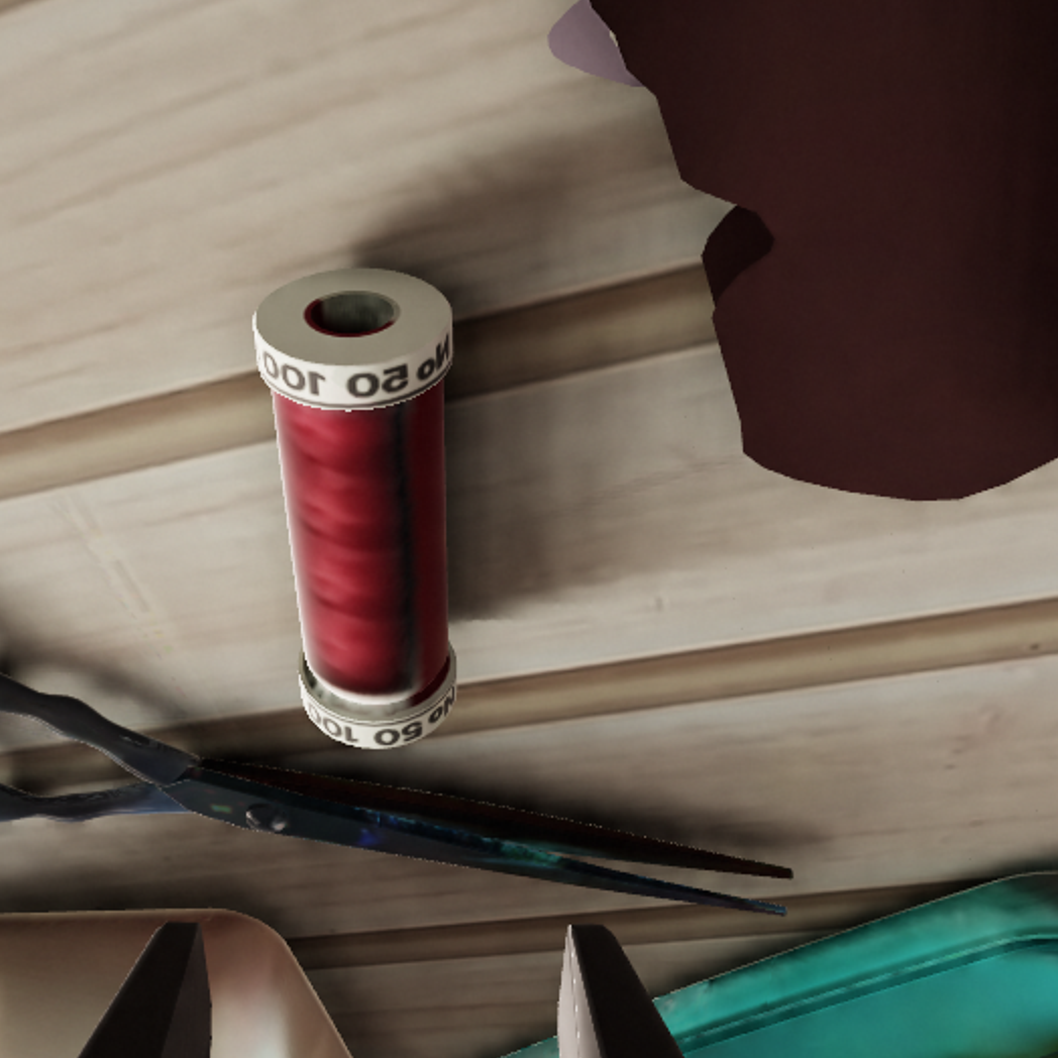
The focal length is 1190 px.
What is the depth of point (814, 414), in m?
0.11
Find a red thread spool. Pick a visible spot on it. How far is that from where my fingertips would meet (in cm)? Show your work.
Where the fingertips would meet: pixel (384, 969), depth ≈ 10.0 cm
Red thread spool: pixel (313, 342), depth ≈ 11.8 cm
Forward = object depth - fingertip depth = 11.8 - 10.0 = 1.8 cm
Right of the fingertips ≈ -0.7 cm
Down from the fingertips ≈ -5.4 cm
Distance = sqrt(forward^2 + right^2 + down^2) = sqrt(1.8^2 + (-0.7)^2 + (-5.4)^2) = 5.7 cm
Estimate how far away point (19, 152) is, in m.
0.13
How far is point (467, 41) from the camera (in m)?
0.12
